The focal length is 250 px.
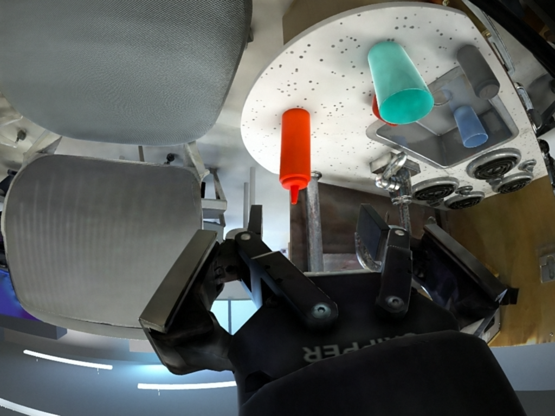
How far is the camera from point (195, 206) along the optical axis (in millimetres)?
466

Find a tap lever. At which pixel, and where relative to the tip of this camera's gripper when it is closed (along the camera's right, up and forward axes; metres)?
[389, 182], offset (0.158, 0.043, 0.211)

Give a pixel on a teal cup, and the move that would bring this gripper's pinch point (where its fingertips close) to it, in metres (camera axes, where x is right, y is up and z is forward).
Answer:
[402, 96], offset (0.093, 0.105, 0.028)

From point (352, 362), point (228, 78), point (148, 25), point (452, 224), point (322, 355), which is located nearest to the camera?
point (352, 362)

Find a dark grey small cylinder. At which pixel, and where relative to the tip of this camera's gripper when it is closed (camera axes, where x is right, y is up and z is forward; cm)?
[481,75], offset (15.4, 11.7, -2.3)

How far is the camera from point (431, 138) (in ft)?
1.349

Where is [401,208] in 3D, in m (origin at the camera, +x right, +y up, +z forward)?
(0.205, -0.001, 0.384)

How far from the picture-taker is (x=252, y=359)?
0.204ft

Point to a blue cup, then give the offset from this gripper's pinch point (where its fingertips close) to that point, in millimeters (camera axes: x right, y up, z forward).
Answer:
(469, 120), offset (293, 146, 147)

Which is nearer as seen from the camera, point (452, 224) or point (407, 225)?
point (407, 225)

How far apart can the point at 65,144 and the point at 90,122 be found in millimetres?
1270

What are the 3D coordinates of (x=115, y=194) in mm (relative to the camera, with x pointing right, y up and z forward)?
(-346, 28, 467)

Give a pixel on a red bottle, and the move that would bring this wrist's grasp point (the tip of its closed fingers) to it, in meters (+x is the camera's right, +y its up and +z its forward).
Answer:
(292,156), offset (-0.006, 0.056, 0.093)

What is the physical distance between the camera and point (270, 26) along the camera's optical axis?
0.670 metres

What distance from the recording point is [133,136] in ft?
1.521

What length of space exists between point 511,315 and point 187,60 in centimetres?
96.0

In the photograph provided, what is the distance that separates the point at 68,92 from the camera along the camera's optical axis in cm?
29.8

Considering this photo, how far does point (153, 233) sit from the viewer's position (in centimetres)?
45.7

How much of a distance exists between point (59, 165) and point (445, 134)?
2.716 ft

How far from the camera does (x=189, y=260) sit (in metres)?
0.094

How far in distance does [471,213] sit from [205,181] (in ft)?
5.689

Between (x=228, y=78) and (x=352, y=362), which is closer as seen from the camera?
(x=352, y=362)
